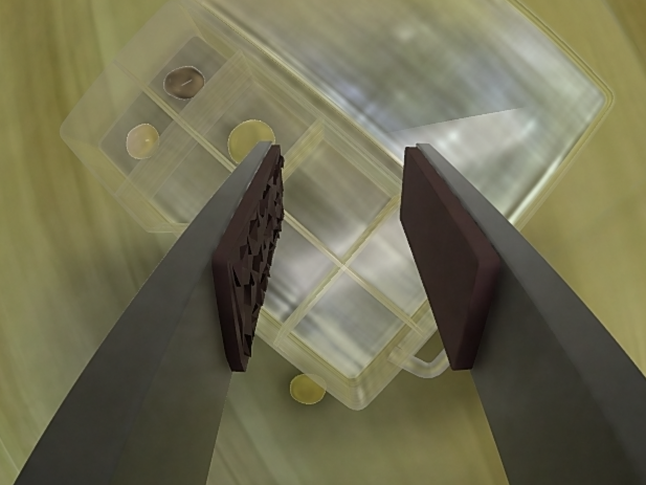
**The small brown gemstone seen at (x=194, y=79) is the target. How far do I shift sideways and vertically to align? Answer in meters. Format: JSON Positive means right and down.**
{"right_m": -0.053, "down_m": -0.023}

